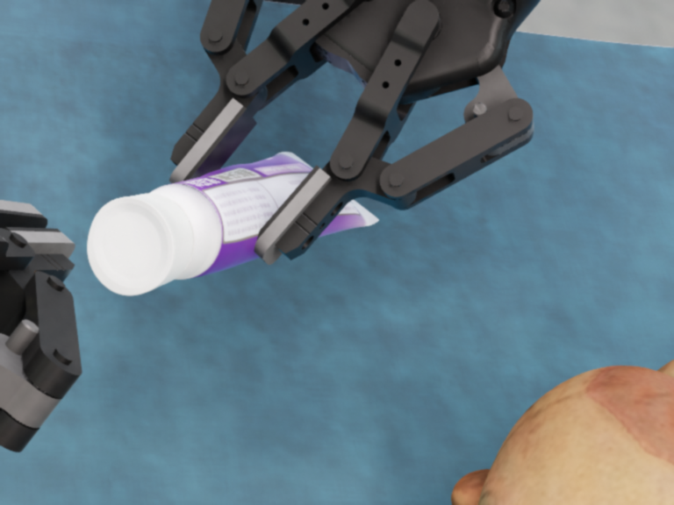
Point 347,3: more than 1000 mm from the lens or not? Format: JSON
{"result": false}
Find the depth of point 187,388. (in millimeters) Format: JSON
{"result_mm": 746}
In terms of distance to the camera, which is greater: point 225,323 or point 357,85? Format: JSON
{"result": "point 357,85"}
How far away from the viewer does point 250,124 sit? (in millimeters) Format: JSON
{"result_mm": 661}
